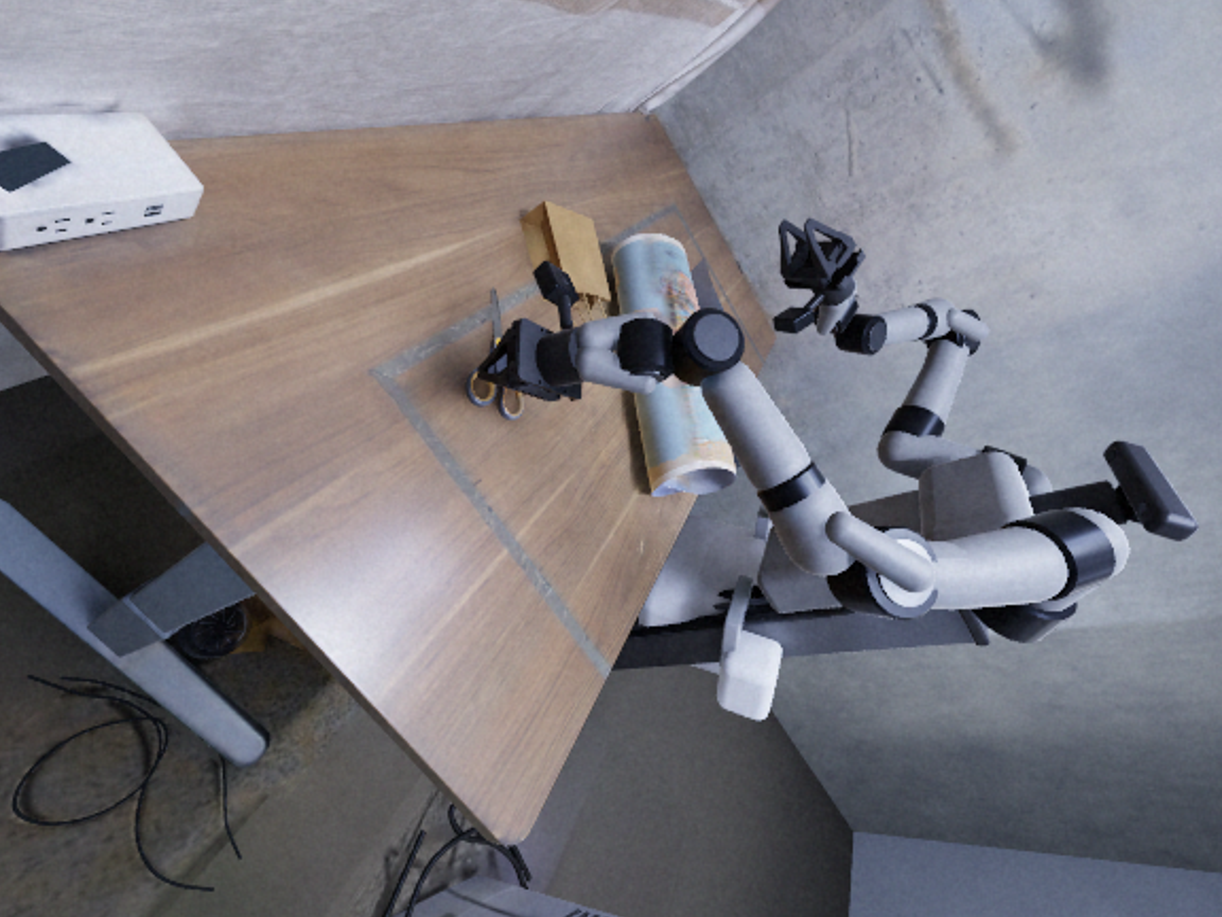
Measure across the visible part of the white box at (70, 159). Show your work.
Physical size ≈ 9.1 cm
Opposite edges: (69, 114), (72, 239)
Size in pixels = √((72 − 69)² + (239 − 114)²) = 125 px
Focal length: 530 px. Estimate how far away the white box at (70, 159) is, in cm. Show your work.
Distance = focal length × physical size / size in pixels = 530 × 9.1 / 125 = 38.6 cm
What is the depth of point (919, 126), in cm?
126.0
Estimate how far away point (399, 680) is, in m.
0.491
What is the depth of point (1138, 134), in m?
1.122
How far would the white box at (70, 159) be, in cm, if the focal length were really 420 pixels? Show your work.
Distance = focal length × physical size / size in pixels = 420 × 9.1 / 125 = 30.6 cm
